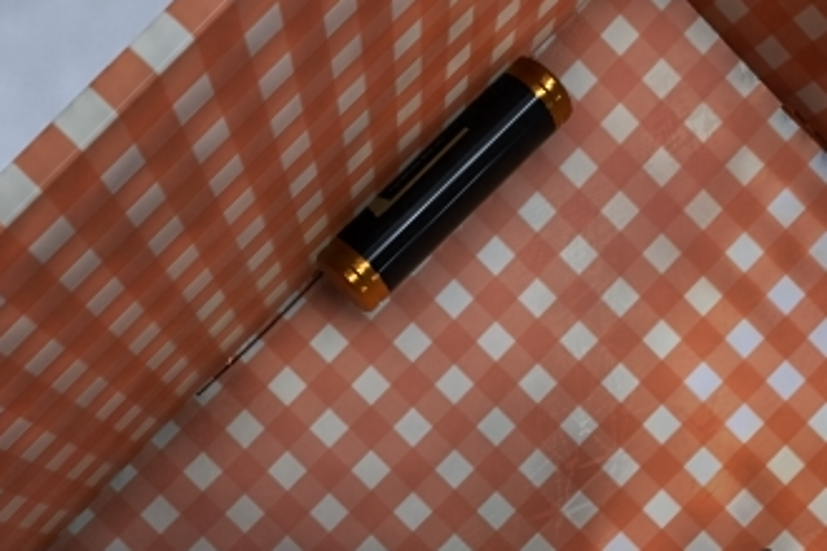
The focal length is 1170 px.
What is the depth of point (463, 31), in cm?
16.9
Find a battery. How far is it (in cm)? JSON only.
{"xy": [456, 174], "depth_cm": 19.4}
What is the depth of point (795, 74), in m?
0.198
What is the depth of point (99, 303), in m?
0.144
